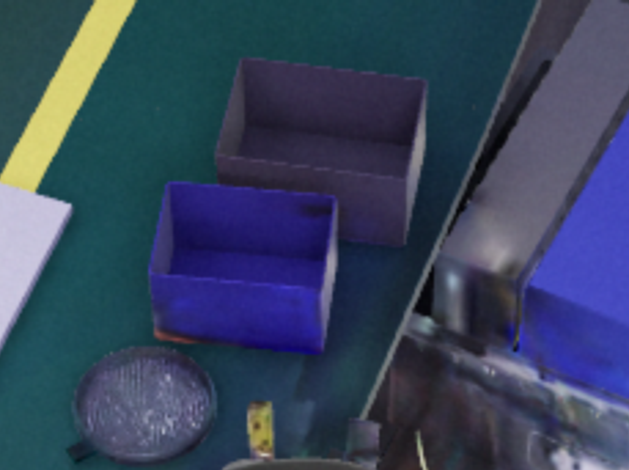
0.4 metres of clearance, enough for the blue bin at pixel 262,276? yes
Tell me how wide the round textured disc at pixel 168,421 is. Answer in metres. 0.12 metres
